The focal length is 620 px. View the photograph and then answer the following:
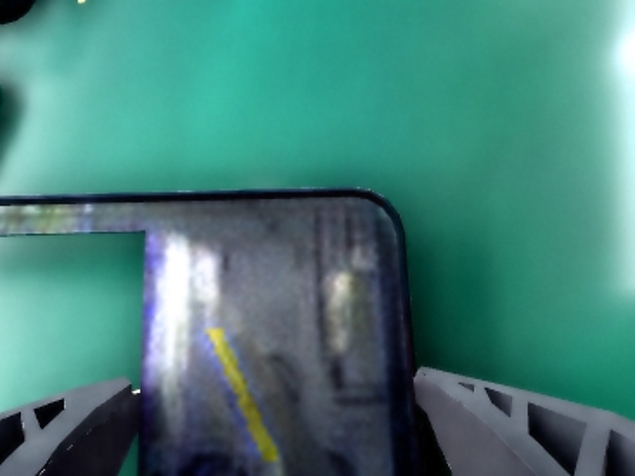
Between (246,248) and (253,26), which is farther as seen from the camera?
(253,26)

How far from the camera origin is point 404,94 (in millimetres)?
172

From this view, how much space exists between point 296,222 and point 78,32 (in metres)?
0.093

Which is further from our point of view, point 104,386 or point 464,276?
point 464,276

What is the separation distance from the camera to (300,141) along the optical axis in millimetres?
166

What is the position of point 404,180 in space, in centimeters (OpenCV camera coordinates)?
(2.3, -1.5, 16.4)

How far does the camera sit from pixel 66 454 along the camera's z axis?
0.083 m

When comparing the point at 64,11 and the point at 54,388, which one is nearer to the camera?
the point at 54,388

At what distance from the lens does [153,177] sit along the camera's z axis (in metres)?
0.161

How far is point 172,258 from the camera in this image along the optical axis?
130 mm

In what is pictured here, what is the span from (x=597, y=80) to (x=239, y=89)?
100 mm

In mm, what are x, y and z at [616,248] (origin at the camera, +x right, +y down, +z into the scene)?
(77, 3, 162)

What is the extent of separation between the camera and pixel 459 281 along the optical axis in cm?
15.8

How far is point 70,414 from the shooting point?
97 millimetres

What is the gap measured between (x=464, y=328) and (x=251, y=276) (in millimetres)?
58

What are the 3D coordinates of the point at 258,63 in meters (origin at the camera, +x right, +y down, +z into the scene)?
(-0.017, -0.049, 0.172)

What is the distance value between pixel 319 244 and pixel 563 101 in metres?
0.088

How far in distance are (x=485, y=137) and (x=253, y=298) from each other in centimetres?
8.2

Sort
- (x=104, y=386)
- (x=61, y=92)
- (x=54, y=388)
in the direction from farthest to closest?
(x=61, y=92), (x=54, y=388), (x=104, y=386)

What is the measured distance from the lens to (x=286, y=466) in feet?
0.394

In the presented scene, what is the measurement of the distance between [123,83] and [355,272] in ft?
0.288

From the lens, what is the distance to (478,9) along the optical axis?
0.593ft

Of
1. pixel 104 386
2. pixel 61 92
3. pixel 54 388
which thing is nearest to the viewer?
pixel 104 386
